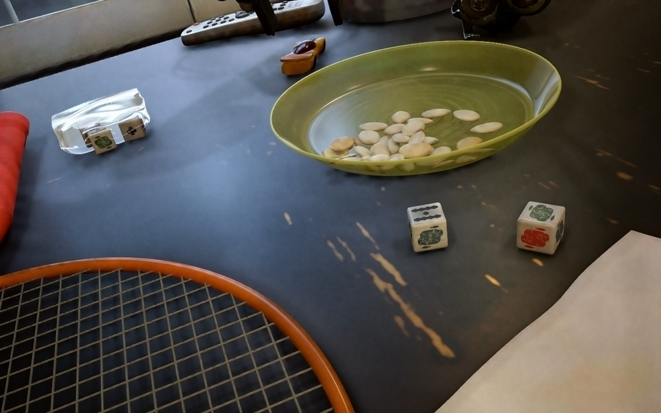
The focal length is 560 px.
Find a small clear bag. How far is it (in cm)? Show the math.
Location: (88, 123)
Endpoints: (58, 140), (146, 108)
Span in pixels = sqrt((146 - 58)^2 + (140 - 108)^2) = 94 px
Actual span: about 7.0 cm
Depth = focal length * actual span / span in pixels = 560 * 7.0 / 94 = 41.7 cm
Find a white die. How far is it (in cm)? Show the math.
Location: (430, 229)
Endpoints: (424, 204), (431, 249)
Span in pixels = sqrt((431 - 424)^2 + (249 - 204)^2) = 46 px
Actual span: about 2.1 cm
Depth = focal length * actual span / span in pixels = 560 * 2.1 / 46 = 25.6 cm
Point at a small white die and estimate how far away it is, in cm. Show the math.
Location: (546, 220)
Endpoints: (536, 251), (544, 203)
Span in pixels = sqrt((544 - 536)^2 + (251 - 203)^2) = 49 px
Actual span: about 2.2 cm
Depth = focal length * actual span / span in pixels = 560 * 2.2 / 49 = 25.1 cm
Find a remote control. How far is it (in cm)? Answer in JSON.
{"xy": [251, 22], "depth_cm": 61.6}
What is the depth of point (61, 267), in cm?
28.5
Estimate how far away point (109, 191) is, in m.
0.375
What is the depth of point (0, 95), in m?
0.620
